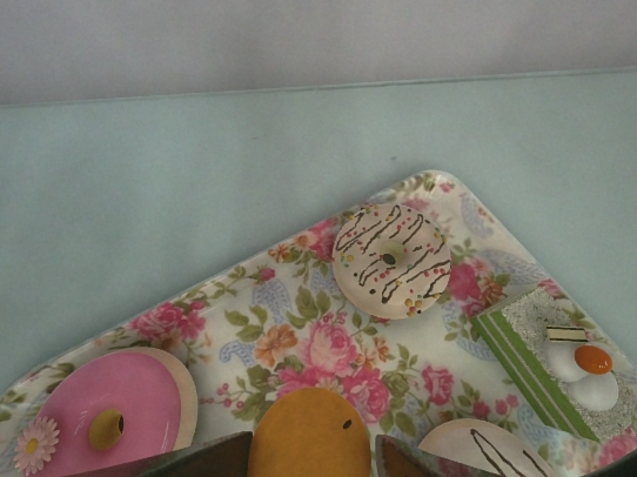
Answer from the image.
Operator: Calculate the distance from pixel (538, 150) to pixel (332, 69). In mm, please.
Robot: Roughly 192 millimeters.
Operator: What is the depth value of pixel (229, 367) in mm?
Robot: Roughly 142 millimeters.
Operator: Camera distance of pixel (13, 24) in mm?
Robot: Roughly 196 millimeters.
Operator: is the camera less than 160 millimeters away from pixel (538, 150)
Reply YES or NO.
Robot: NO.
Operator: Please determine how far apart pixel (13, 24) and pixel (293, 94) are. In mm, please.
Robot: Roughly 200 millimeters.
